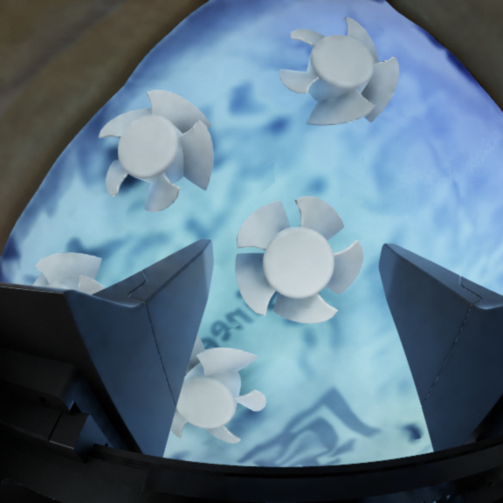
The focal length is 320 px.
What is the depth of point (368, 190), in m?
0.124
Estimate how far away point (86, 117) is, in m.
0.123
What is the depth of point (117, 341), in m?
0.051
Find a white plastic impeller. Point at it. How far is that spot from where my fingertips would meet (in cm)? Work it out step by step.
Where the fingertips would meet: pixel (298, 255), depth: about 11.2 cm
White plastic impeller: pixel (313, 259), depth: about 10.2 cm
Ahead = object depth - fingertip depth = 10.2 - 11.2 = -1.0 cm
Right of the fingertips: about 0.4 cm
Down from the fingertips: about 0.1 cm
Distance = sqrt(ahead^2 + right^2 + down^2) = sqrt((-1.0)^2 + 0.4^2 + 0.1^2) = 1.1 cm
